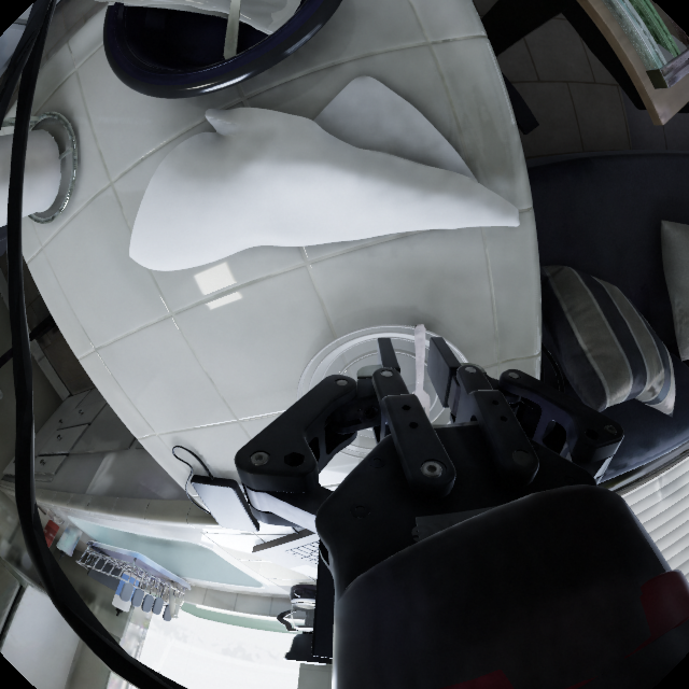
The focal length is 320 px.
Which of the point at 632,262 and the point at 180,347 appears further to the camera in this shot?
the point at 632,262

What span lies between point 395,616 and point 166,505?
78.1cm

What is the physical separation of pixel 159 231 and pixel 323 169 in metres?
0.122

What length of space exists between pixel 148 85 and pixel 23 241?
0.298 metres

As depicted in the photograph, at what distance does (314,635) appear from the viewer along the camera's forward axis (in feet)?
1.019

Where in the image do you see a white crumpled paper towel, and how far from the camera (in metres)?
[298,166], 0.176 metres

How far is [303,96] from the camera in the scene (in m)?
0.191

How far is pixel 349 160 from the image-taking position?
7.08 inches

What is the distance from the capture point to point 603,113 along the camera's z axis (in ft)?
2.478

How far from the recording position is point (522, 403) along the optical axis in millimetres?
124

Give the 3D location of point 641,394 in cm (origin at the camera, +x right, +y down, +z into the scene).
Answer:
(66.7, 11.3, 49.0)

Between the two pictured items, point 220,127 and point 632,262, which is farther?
point 632,262

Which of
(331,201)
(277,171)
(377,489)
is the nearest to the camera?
(377,489)

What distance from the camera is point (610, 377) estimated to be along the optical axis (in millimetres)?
465

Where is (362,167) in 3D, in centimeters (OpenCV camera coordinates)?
(1.1, -11.4, 18.3)

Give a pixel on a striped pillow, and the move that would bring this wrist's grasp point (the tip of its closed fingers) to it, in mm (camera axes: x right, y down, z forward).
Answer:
(592,349), offset (483, 4, 353)

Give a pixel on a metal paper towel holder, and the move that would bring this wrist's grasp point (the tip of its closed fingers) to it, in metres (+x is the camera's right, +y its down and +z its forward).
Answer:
(72,150), offset (-0.307, -0.200, 0.020)

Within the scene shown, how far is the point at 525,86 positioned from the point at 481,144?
1.141 meters

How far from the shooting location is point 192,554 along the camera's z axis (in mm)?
940

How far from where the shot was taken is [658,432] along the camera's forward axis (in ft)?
1.879

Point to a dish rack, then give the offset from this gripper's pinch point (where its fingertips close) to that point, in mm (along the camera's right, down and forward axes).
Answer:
(124, 556), offset (-888, 814, 659)
